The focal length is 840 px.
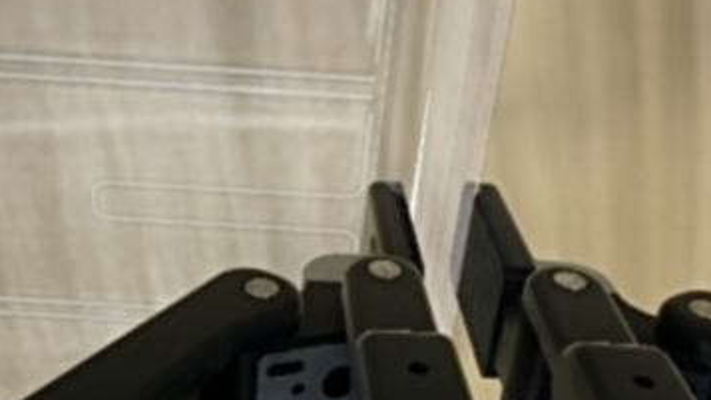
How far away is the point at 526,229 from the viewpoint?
20.9cm

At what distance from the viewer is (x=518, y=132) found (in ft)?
0.651

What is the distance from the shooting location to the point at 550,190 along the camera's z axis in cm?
20.5

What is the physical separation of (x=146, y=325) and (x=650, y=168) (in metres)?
0.138

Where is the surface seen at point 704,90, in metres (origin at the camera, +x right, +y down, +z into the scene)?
(0.077, -0.024, 0.197)

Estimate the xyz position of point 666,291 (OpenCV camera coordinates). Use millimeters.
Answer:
(78, 23, 219)

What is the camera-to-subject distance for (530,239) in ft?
0.691

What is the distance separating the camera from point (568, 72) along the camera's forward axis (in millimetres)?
193

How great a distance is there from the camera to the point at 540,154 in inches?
7.92

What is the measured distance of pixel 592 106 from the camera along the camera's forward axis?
19.7 centimetres

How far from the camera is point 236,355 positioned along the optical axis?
4.34 inches

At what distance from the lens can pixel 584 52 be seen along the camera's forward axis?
192 millimetres

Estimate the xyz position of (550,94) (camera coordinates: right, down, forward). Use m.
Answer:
(0.043, -0.023, 0.195)
